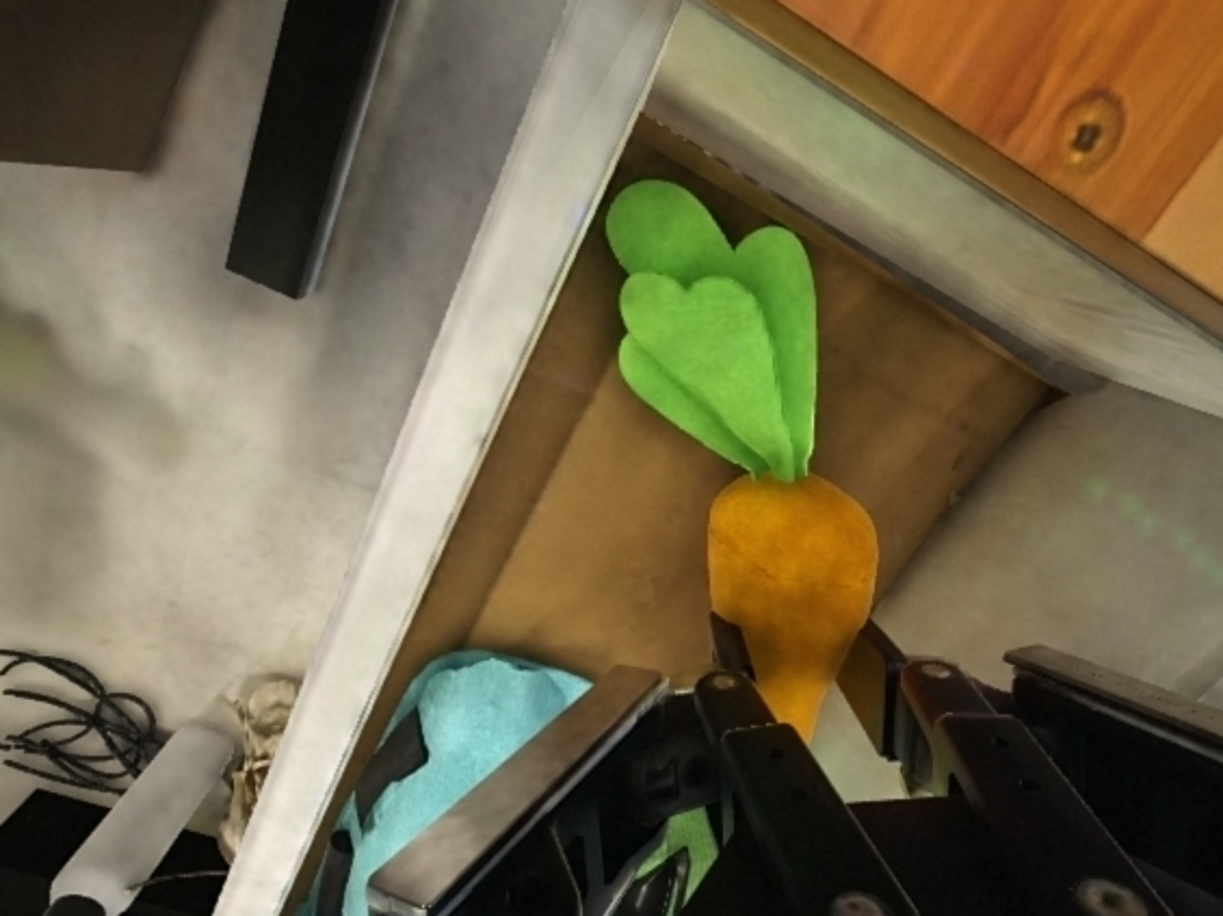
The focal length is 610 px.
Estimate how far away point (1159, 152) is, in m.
0.072
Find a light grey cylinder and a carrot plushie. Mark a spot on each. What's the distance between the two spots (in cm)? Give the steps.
Light grey cylinder: at (91, 867), depth ~ 63.4 cm
Carrot plushie: at (721, 308), depth ~ 13.1 cm
Offset across the image ~ 73.9 cm
Depth offset = 63.4 - 13.1 = 50.3 cm
Total distance = sqrt(offset across the image**2 + depth offset**2) = sqrt(73.9**2 + 50.3**2) = 89.4 cm
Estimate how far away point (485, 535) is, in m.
0.177
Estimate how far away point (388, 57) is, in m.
0.537
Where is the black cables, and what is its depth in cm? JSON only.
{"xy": [59, 754], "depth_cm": 81.0}
